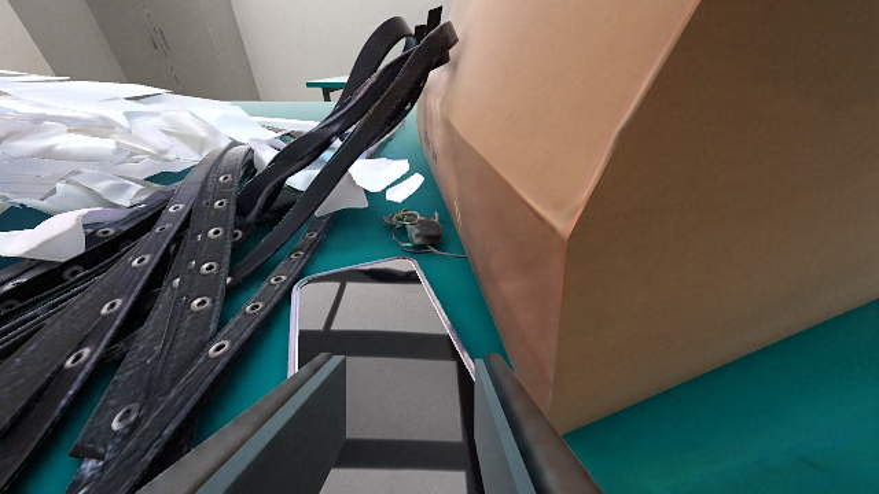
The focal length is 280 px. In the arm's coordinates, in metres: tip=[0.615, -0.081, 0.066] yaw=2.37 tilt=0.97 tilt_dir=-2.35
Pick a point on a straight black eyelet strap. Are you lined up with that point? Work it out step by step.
Straight black eyelet strap: at (176, 401)
Where the gripper would land, going straight down: (416, 469)
Error right in the picture ≈ -0.099 m
Error up in the picture ≈ 0.021 m
Picture right, in the arm's axes = (cos(yaw), sin(yaw)) = (cos(2.37), sin(2.37)) = (-0.717, 0.697)
Picture up, in the arm's axes = (-sin(yaw), cos(yaw)) = (-0.697, -0.717)
Move = error right × picture right + error up × picture up = -0.099 × (-0.717, 0.697) + 0.021 × (-0.697, -0.717) = (0.056, -0.084) m
Target = tip + move = (0.615, -0.081) + (0.056, -0.084) = (0.671, -0.165) m
Distance to move = √(0.056² + (-0.084)²) = 0.101 m
Lined up (within 0.02 m)? 0.101 ≥ 0.02, so no
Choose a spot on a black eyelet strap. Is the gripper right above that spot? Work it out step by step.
Black eyelet strap: at (17, 445)
Where the gripper would land, going straight down: (416, 469)
Error right in the picture ≈ -0.151 m
Error up in the picture ≈ 0.008 m
Picture right, in the arm's axes = (cos(yaw), sin(yaw)) = (cos(2.37), sin(2.37)) = (-0.717, 0.697)
Picture up, in the arm's axes = (-sin(yaw), cos(yaw)) = (-0.697, -0.717)
Move = error right × picture right + error up × picture up = -0.151 × (-0.717, 0.697) + 0.008 × (-0.697, -0.717) = (0.103, -0.111) m
Target = tip + move = (0.615, -0.081) + (0.103, -0.111) = (0.718, -0.192) m
Distance to move = √(0.103² + (-0.111)²) = 0.151 m
Lined up (within 0.02 m)? 0.151 ≥ 0.02, so no
